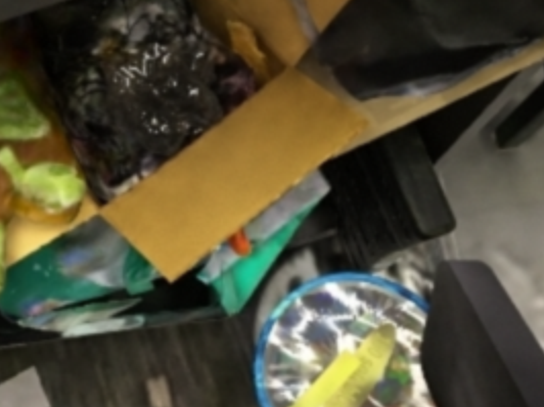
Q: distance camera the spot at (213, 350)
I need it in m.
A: 1.35
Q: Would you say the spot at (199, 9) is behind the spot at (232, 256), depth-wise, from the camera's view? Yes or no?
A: No.
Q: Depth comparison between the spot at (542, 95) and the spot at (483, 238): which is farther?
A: spot at (483, 238)
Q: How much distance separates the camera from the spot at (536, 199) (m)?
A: 1.45
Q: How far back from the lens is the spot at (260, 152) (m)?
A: 0.55
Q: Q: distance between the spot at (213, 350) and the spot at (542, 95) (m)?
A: 0.73
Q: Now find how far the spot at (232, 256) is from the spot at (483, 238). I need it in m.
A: 0.68
